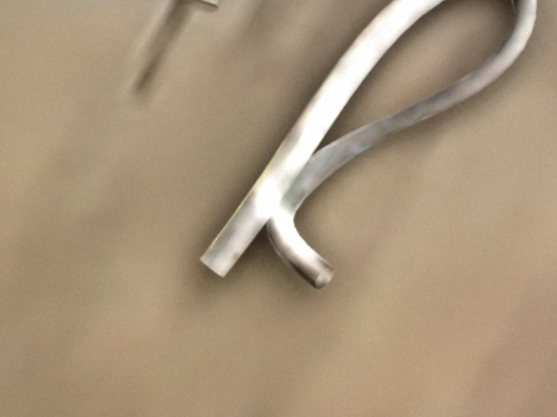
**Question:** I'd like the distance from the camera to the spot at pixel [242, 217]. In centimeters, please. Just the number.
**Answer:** 45.8

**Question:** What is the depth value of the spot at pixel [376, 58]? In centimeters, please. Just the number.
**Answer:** 46.7

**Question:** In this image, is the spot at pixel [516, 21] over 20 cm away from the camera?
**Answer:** yes

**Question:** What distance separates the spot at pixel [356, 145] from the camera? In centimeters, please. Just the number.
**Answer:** 46.4

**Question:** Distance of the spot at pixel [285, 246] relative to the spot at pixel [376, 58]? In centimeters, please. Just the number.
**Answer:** 3.2

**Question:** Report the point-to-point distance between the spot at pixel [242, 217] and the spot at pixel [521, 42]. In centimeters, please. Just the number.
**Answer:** 4.7

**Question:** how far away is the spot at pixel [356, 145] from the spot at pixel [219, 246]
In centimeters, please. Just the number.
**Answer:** 2.5

